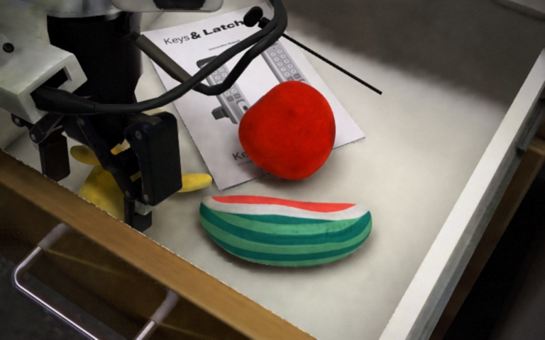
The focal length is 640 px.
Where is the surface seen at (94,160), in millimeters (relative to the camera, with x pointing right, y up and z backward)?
(-132, 7, -477)

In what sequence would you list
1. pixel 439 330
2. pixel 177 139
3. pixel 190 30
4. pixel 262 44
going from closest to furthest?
pixel 262 44
pixel 177 139
pixel 190 30
pixel 439 330

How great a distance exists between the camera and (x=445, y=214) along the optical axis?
1.757ft

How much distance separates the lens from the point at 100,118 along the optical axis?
1.385 feet

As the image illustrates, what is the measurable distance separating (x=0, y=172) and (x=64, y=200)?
0.05 meters

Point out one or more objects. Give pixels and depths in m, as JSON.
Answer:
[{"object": "watermelon slice plush", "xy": [309, 235], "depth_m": 0.468}]

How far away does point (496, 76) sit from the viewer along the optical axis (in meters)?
0.64

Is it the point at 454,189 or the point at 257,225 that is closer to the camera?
the point at 257,225

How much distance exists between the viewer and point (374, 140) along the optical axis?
0.58m

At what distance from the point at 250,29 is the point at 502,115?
10.47 inches

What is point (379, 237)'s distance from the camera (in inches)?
20.50

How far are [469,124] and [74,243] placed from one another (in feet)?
1.24

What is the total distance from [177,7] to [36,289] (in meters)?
1.04

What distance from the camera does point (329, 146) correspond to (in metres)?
0.52

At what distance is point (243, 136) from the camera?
1.700 feet

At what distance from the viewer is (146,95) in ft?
2.01

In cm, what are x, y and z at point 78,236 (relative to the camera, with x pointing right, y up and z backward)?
(-11.5, -3.9, -38.2)

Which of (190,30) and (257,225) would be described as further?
(190,30)
